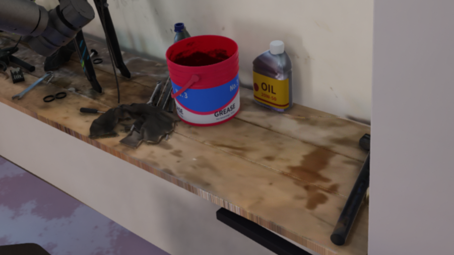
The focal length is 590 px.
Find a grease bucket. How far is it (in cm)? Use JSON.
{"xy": [213, 74], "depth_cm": 154.0}
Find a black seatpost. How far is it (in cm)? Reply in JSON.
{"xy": [349, 217], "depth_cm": 121.4}
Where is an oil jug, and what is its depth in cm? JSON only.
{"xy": [275, 73], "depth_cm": 160.7}
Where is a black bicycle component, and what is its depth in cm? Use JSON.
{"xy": [2, 60], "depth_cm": 201.1}
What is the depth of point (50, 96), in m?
1.823
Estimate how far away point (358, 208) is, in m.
1.254
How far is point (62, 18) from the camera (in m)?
1.296
